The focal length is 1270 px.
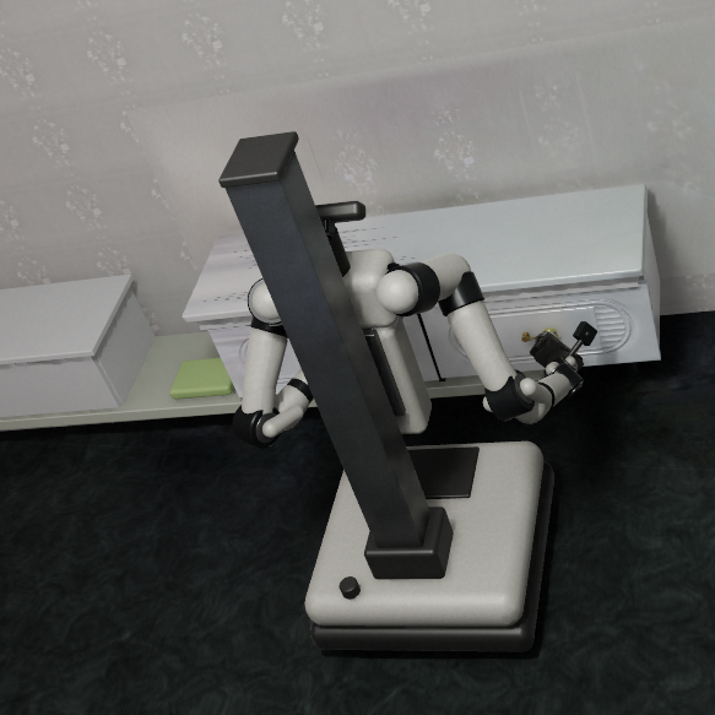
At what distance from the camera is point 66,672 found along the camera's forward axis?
3.041 meters

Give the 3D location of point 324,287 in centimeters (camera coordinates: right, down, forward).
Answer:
(-5.8, -12.2, 221.7)

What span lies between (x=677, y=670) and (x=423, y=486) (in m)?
0.662

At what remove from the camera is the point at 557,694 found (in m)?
2.614

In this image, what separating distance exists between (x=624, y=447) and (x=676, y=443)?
0.121m

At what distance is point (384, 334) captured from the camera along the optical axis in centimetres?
244.3

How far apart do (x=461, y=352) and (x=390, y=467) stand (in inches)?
27.54

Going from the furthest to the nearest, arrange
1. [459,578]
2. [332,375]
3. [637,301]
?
[637,301] > [459,578] > [332,375]

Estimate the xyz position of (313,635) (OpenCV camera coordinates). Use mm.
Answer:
(-94, 597, 2788)

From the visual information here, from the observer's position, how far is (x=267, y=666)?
9.451ft

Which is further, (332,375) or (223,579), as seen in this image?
(223,579)

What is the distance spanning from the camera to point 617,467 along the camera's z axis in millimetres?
3009

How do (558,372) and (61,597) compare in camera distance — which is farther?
(61,597)

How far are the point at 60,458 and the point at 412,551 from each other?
1390 millimetres

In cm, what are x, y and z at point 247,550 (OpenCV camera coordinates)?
(-27.0, 47.0, 316.3)

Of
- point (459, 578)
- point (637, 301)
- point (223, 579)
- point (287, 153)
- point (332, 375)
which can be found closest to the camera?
point (287, 153)

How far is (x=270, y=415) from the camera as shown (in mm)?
2614

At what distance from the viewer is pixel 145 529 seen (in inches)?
130.85

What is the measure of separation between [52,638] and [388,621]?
3.030 feet

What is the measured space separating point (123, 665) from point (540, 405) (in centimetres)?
119.7

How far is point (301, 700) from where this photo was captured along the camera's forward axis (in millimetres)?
2787

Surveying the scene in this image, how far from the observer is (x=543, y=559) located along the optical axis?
280.1 cm

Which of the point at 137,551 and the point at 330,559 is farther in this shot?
the point at 137,551
